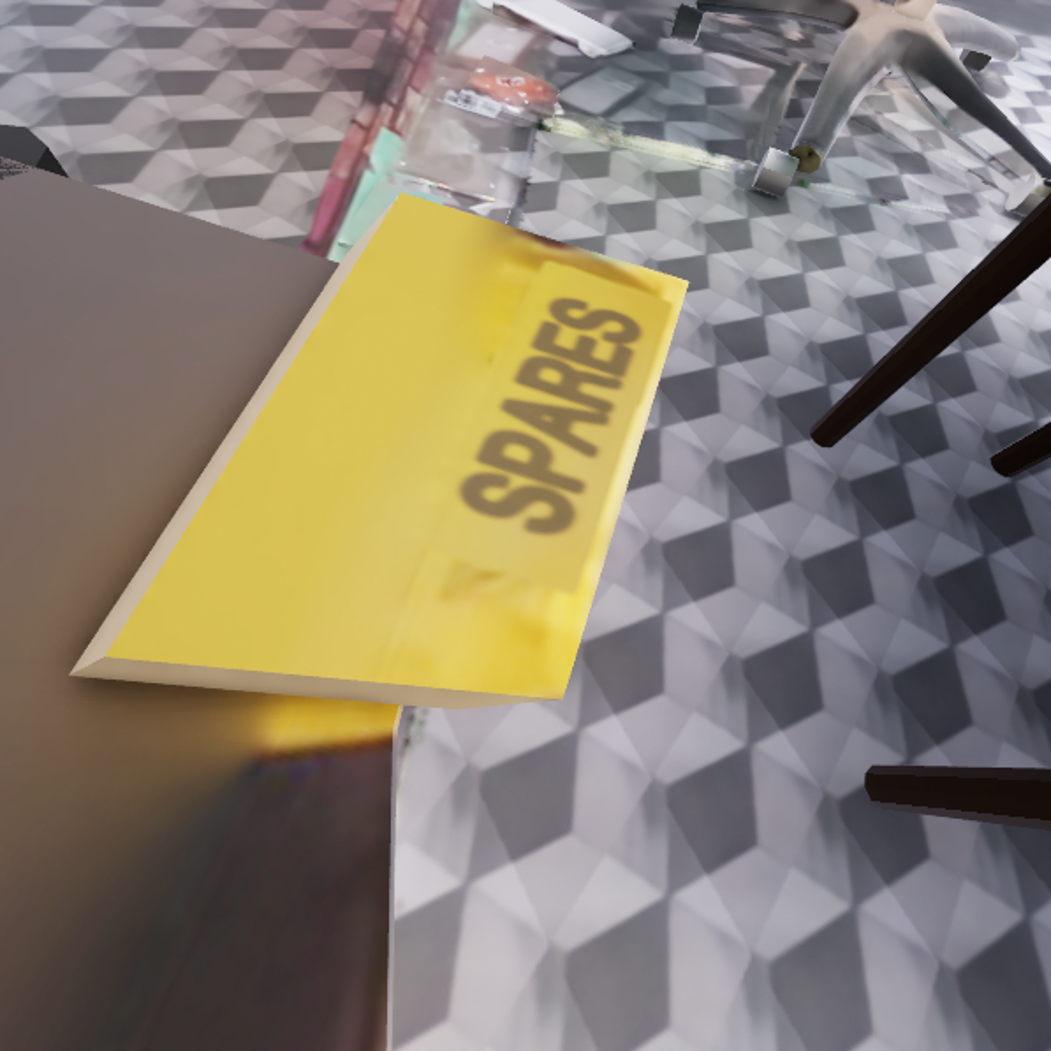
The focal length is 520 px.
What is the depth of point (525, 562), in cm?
10.2
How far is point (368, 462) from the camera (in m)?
0.11
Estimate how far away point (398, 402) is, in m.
0.11
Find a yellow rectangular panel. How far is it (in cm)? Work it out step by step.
Pixel: (433, 497)
Endpoints: (229, 431), (609, 546)
Size in pixels = √((609 - 229)² + (546 - 431)²) = 397 px
True size ≈ 8.3 cm
Distance from the camera = focal length × true size / size in pixels = 520 × 8.3 / 397 = 10.9 cm
